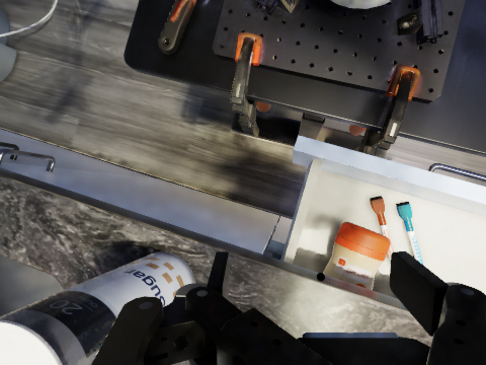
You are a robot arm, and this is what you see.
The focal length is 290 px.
how much to nudge the hand left or right for the blue marker at [412, 241]
(in centimeters)
Answer:
22.2 cm right
From the wrist camera, does pixel [149, 227] show up left or right of the gripper?
Answer:
left
Say whether pixel [305, 213] is less than 30 cm from the pincer tips.
Answer:
yes
From the fingertips, how far forward (along the gripper axis) is the blue marker at [412, 241] in centimeters?
Answer:
26.5 cm
Compute the distance between the fingertips and pixel [86, 205]. (in centimeters)
Answer:
27.8 cm
